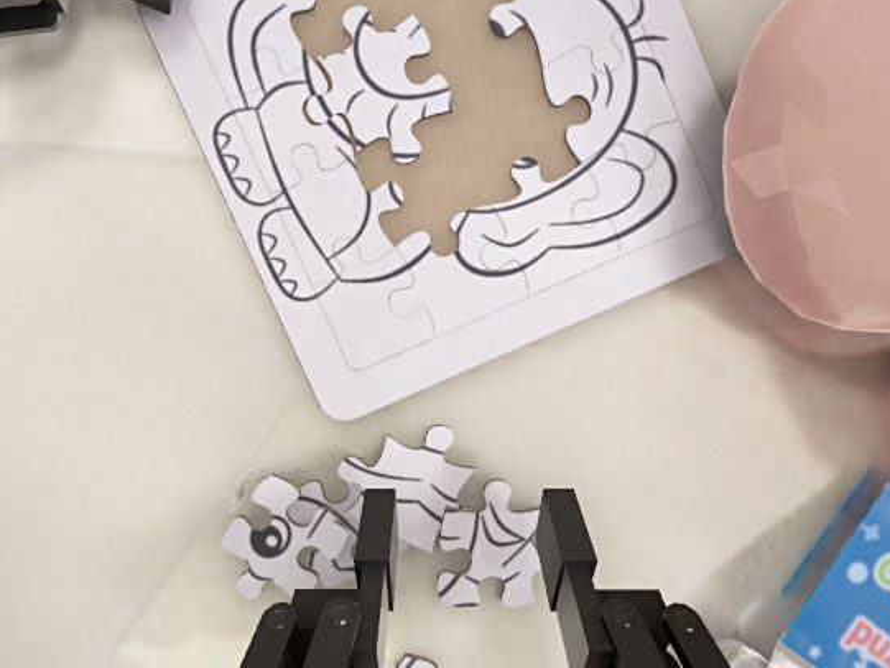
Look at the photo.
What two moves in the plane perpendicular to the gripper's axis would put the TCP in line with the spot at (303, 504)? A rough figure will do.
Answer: To line the gripper up with the spot at (303, 504) in its own frame, it should move 5cm to the left and 2cm down.
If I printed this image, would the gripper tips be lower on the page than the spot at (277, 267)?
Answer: Yes.
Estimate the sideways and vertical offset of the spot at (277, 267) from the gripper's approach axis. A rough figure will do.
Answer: To line the gripper up with the spot at (277, 267) in its own frame, it should move 5cm to the left and 4cm up.
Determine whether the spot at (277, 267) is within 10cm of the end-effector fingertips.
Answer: Yes.
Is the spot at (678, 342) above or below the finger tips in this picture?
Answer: The spot at (678, 342) appears above the finger tips in the picture.
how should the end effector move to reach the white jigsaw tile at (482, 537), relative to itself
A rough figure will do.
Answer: It needs 1cm to the right, 3cm down and 1cm forward.
